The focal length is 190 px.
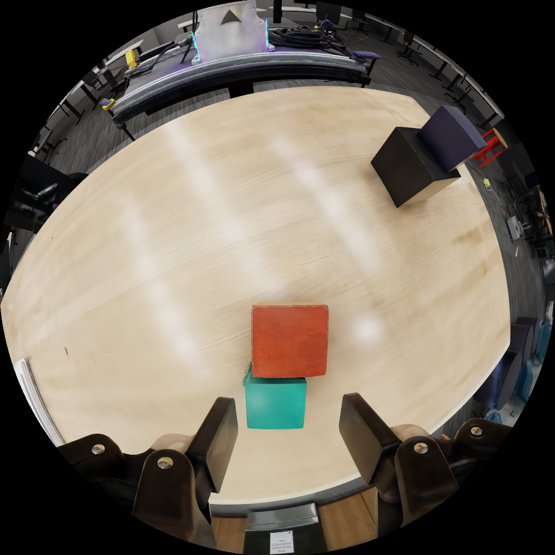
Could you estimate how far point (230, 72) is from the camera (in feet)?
0.69

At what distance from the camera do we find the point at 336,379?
0.17m

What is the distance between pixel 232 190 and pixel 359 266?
0.15 meters

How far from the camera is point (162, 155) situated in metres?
0.18

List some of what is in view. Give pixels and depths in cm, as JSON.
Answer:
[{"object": "black block", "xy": [406, 184], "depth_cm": 15.0}, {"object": "red-orange block", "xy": [282, 339], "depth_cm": 11.8}, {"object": "dark blue block", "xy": [436, 133], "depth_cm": 9.7}]

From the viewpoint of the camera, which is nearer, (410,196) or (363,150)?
(410,196)

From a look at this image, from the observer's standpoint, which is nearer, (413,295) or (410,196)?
(410,196)

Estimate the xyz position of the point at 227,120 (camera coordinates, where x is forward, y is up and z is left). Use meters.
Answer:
(0.189, 0.208, 0.067)

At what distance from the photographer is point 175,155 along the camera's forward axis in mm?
183

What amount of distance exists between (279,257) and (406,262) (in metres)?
0.14

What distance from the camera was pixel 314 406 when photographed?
0.531ft

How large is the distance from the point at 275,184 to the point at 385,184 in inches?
5.06

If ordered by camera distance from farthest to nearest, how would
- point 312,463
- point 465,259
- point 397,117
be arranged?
point 397,117
point 465,259
point 312,463

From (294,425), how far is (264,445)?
0.284 feet

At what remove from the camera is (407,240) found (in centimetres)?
17.9

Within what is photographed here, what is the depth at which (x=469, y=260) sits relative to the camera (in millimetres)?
181

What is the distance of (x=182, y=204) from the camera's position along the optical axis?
17.7cm

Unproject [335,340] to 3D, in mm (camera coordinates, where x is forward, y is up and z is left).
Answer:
(168, -59, -55)
